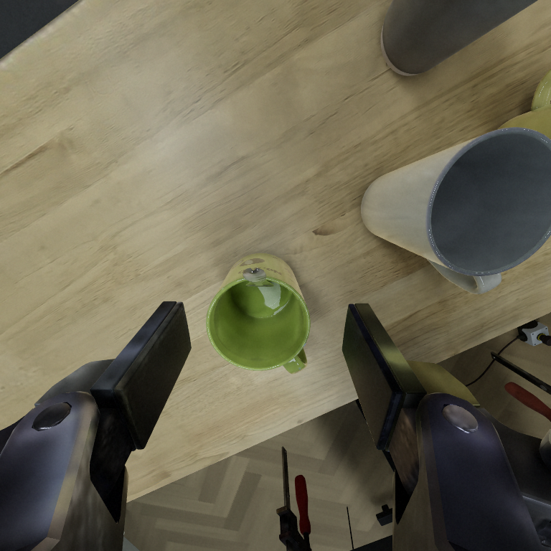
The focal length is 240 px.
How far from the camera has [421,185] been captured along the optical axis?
0.151m

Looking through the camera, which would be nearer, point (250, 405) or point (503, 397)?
point (250, 405)

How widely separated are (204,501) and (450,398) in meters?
1.845

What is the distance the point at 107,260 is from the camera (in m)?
0.272

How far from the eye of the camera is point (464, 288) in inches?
8.08

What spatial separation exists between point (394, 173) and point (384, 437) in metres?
0.213

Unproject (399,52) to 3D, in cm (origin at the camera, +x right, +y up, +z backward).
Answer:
(10.4, 18.8, -20.3)

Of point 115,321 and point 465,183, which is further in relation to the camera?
point 115,321

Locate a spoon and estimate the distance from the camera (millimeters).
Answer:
[258,275], 121 millimeters

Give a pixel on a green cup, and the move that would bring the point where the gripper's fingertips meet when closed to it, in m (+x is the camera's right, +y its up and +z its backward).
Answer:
(274,328), offset (0.002, -0.042, -0.173)

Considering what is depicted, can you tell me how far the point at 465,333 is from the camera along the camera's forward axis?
0.315 metres

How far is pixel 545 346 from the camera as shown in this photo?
3.698ft

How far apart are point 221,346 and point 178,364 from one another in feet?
0.431

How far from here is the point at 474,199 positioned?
0.198 m

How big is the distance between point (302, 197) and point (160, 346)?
227mm

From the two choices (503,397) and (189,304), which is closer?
(189,304)

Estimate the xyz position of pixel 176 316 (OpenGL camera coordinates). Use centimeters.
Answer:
(-3.2, -1.3, -7.7)

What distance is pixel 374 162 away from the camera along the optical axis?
252 mm

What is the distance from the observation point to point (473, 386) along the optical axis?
1.179 m
